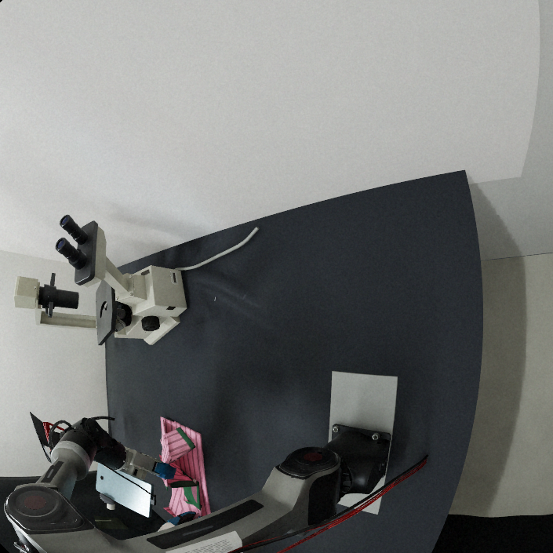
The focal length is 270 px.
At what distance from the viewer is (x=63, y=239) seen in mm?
354

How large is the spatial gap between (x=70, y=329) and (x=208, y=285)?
0.992m

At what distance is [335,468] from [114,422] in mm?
1320

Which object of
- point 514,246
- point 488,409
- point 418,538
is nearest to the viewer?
point 418,538

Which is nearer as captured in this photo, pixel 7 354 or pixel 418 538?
pixel 418 538

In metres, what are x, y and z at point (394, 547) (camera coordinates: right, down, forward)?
(0.193, 0.453, 0.252)

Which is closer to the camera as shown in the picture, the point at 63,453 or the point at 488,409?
the point at 63,453

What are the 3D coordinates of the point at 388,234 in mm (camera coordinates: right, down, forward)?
(165, -62, 368)

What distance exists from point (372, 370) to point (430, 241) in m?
0.200

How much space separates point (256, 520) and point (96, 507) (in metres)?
1.186

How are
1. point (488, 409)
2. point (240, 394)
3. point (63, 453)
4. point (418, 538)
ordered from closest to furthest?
point (63, 453) < point (418, 538) < point (240, 394) < point (488, 409)

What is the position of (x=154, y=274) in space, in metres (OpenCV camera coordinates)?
(-0.311, -0.003, 0.636)

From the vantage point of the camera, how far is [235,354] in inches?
21.15

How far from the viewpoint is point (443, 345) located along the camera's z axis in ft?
0.971

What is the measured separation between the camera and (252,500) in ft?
0.666

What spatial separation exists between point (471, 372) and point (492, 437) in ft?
2.798

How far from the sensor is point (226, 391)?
1.781ft

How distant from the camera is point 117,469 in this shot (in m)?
0.340

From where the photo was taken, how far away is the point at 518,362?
0.662m

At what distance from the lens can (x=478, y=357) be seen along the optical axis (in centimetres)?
26.2

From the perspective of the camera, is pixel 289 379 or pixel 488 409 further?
pixel 488 409

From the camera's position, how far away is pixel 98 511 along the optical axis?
64.1 centimetres

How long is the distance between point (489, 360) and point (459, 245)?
2.577 feet
